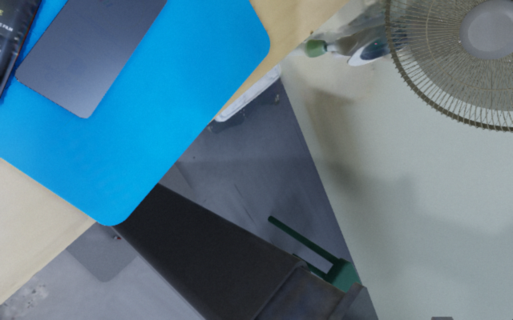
What is the remaining forward travel for the fingers to reach the blue mat at pixel <139, 145> (centimeters)?
Answer: 24.6 centimeters
you're the gripper. is the dark grey rectangular sheet at pixel <74, 47> less than 10 centimeters from your fingertips? True or false?
Answer: false
Tell me the gap between the fingertips and the spot at pixel <172, 61>. I need it in centimeters.
Answer: 31.0 centimeters
